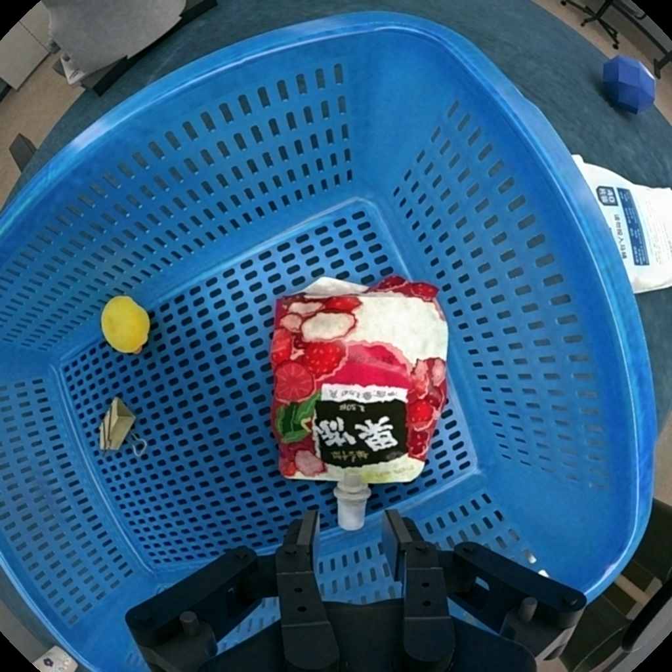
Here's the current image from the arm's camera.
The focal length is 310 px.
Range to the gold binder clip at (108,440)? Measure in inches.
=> Estimated at 5.6 inches.
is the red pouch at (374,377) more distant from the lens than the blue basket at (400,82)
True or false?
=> true
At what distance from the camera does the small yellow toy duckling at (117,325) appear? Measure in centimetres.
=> The small yellow toy duckling at (117,325) sits about 13.9 centimetres away.
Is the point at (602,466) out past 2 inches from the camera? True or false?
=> true
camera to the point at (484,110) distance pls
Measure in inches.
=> Approximately 3.0 inches.
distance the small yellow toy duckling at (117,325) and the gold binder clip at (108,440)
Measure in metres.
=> The distance is about 0.070 metres.
